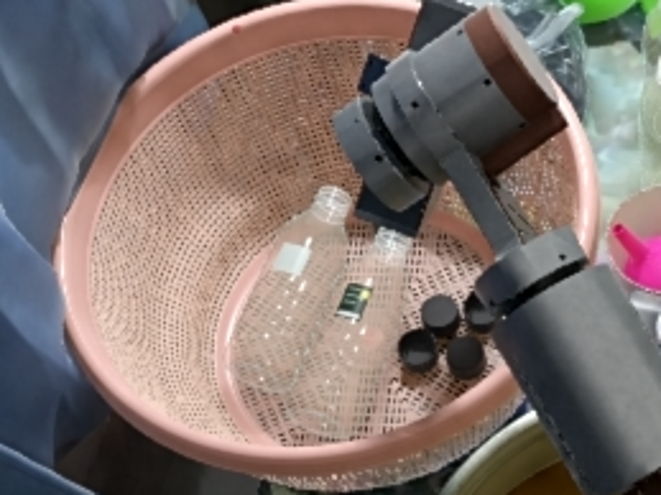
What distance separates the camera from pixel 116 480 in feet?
4.565

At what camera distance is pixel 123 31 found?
43.34 inches

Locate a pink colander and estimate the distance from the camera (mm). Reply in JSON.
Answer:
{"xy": [253, 450], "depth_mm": 983}

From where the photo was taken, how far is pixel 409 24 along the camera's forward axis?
1.166 m

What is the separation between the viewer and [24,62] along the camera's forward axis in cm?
100.8

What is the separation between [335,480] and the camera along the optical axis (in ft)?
3.464

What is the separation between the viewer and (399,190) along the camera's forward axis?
778mm

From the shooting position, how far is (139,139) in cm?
118.3
